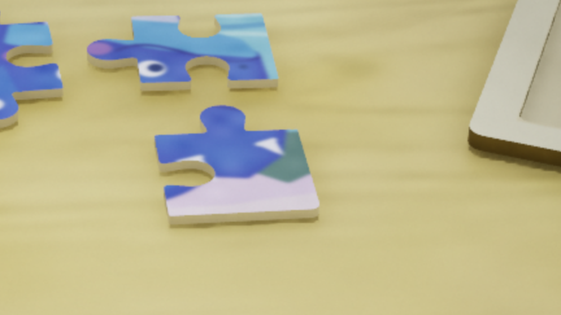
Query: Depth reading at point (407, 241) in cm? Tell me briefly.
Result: Looks like 37 centimeters.
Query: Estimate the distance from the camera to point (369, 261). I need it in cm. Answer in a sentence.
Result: It's 36 centimeters away.
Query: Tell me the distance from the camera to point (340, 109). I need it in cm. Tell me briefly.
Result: 40 centimeters or so.
